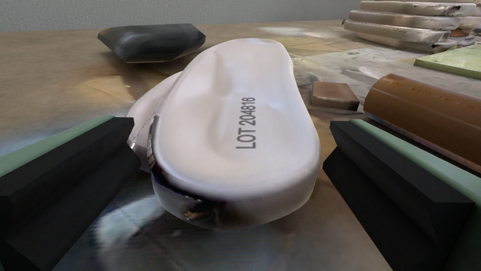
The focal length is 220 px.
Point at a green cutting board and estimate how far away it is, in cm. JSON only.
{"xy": [465, 56], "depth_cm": 39.9}
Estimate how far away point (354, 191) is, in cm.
6.9
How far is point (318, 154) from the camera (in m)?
0.083
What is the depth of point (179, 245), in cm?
9.7
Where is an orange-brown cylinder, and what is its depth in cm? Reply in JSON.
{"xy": [452, 112], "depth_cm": 14.0}
